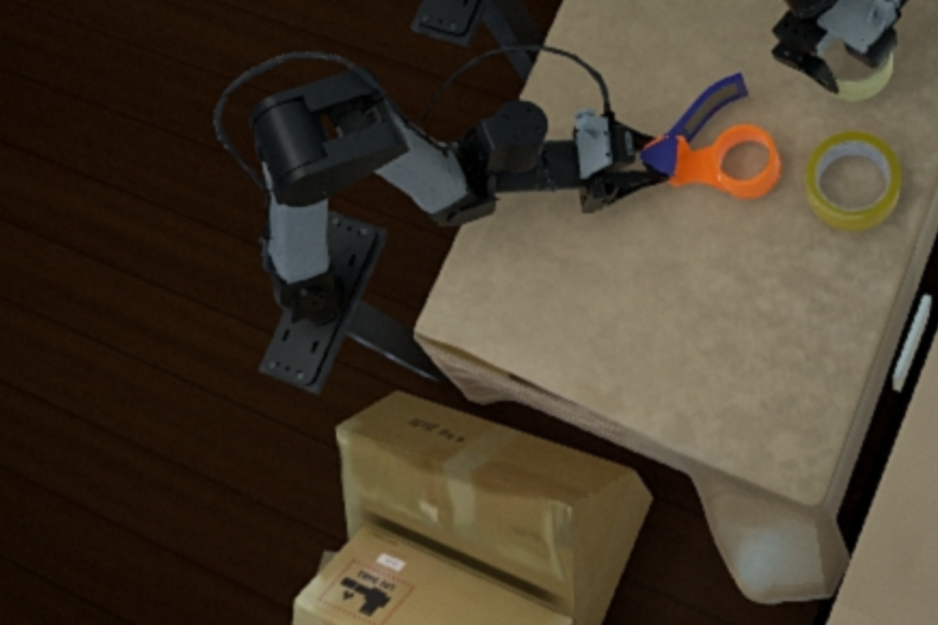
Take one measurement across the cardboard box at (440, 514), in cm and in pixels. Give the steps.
True size ~ 40.6 cm
Endpoints: (341, 474), (616, 586)
Apparent size = sqrt((616 - 341)**2 + (586 - 474)**2) = 297 px
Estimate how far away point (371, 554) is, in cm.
172.0
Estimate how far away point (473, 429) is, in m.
1.765
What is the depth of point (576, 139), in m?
1.491
